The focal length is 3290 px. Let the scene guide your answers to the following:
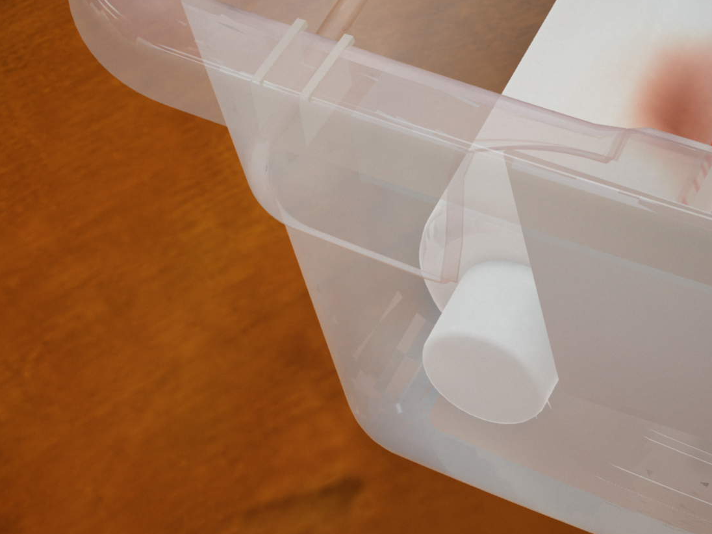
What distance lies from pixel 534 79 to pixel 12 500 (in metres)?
0.13

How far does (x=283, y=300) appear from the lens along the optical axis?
670 mm

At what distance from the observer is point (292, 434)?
2.125ft

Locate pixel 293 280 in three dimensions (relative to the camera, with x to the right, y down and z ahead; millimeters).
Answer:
(-13, 3, 673)

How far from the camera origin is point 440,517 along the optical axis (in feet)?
2.06

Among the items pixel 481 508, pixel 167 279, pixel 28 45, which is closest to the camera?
pixel 481 508

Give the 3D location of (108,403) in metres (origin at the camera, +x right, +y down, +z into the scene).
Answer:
(-0.050, 0.028, 0.662)

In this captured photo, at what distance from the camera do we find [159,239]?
688mm

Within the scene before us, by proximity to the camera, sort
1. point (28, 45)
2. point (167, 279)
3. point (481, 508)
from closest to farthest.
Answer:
point (481, 508), point (167, 279), point (28, 45)

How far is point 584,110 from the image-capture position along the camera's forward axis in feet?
2.03

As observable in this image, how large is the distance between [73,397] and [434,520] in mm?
84

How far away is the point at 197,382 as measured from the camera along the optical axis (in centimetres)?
66.1

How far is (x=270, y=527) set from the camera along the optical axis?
63.5 cm

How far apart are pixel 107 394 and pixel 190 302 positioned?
2.7 cm

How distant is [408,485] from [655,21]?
101mm

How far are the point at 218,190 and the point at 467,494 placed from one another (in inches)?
3.94

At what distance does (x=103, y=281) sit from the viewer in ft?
2.24

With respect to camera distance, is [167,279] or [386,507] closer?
[386,507]

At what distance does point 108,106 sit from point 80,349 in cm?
6.8

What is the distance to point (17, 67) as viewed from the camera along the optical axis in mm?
731

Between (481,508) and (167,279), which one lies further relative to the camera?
(167,279)

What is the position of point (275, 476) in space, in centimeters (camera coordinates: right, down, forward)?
(-1.6, 4.1, 64.2)
